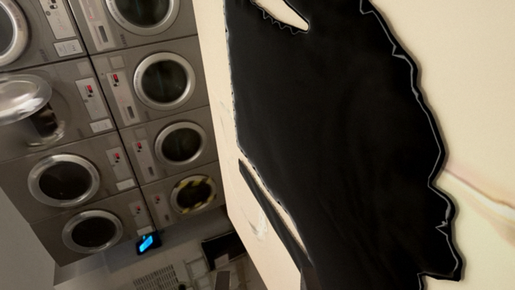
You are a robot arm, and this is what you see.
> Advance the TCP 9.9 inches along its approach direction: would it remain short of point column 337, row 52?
No.
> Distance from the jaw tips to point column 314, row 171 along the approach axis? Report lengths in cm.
~27.4 centimeters.
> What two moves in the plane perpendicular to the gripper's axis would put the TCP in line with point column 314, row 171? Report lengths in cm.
8.9 centimeters to the right, 4.9 centimeters down.
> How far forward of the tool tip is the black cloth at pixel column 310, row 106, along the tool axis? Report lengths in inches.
~10.1 inches.
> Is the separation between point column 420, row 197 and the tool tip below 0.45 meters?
Yes.
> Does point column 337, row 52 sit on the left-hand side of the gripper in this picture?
No.
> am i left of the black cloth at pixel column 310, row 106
Yes.
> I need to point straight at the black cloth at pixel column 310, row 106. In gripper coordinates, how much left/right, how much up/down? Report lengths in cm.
7.5 centimeters to the right, 4.8 centimeters up.
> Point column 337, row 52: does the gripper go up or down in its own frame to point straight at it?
Up.
